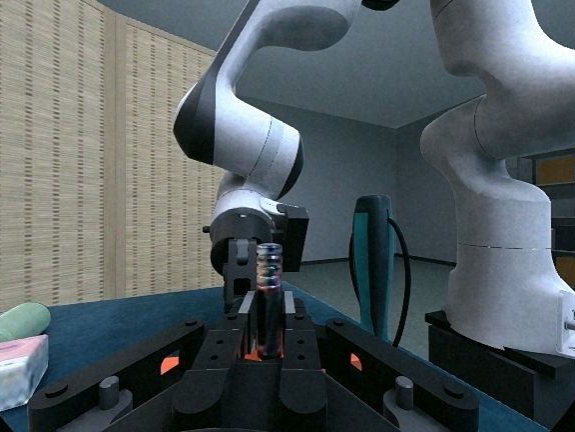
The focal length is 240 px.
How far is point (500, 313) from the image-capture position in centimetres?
34.9

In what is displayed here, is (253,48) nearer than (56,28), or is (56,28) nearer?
(253,48)

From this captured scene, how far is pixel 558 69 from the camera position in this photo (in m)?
0.298

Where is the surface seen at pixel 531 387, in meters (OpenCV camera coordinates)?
(0.301, 0.212, 0.305)

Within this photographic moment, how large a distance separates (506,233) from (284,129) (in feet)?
1.145

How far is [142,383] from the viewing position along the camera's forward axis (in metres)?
0.084

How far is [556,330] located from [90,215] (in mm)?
1178

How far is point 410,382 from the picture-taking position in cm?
7.5

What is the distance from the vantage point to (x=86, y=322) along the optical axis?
0.423 meters

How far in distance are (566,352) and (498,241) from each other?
154 mm

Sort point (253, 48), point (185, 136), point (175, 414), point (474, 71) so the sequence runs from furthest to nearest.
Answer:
point (474, 71), point (253, 48), point (185, 136), point (175, 414)

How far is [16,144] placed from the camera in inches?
26.88

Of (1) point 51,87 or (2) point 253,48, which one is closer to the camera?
(2) point 253,48

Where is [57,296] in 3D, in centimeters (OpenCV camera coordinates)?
(-75.5, 26.2, 75.5)

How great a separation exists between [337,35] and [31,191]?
3.123ft

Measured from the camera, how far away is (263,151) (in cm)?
30.9

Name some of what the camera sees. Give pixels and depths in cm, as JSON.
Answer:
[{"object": "large screwdriver", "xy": [373, 215], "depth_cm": 15.6}]

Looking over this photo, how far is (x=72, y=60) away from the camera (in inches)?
30.95
